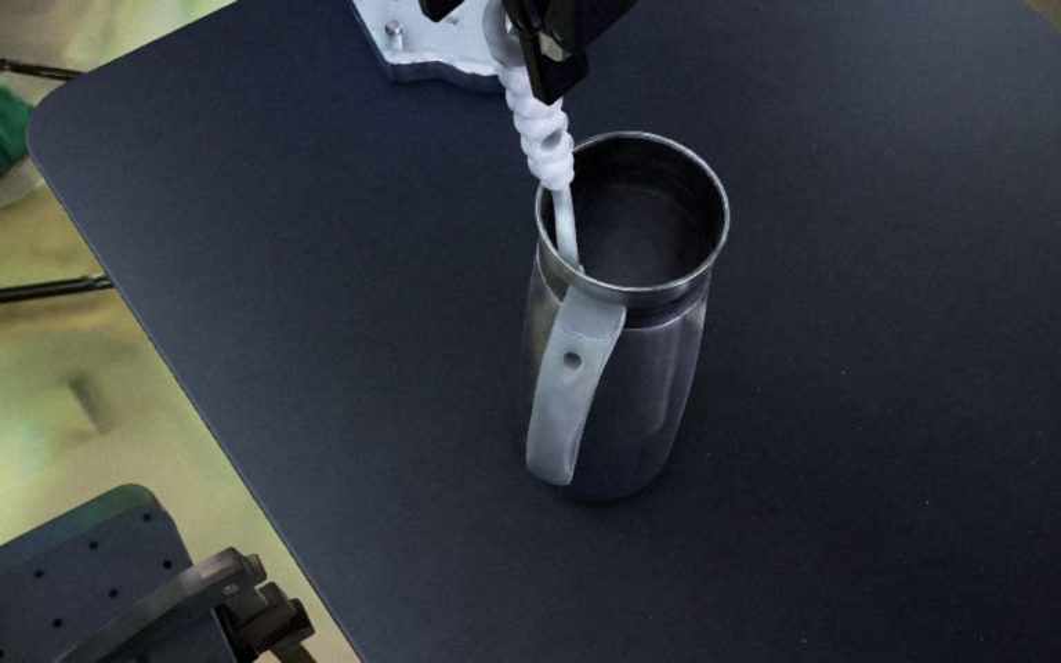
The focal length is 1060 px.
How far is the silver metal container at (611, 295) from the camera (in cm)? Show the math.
True size: about 17.7 cm
Edges: (564, 494), (651, 134)
Size in the image = sqrt((651 - 564)^2 + (494 - 134)^2) = 370 px
Distance from the camera = focal length * true size / size in the image = 1060 * 17.7 / 370 = 50.7 cm
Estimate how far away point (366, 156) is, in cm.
75.4
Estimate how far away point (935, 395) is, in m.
0.668
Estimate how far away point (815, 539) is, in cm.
62.1
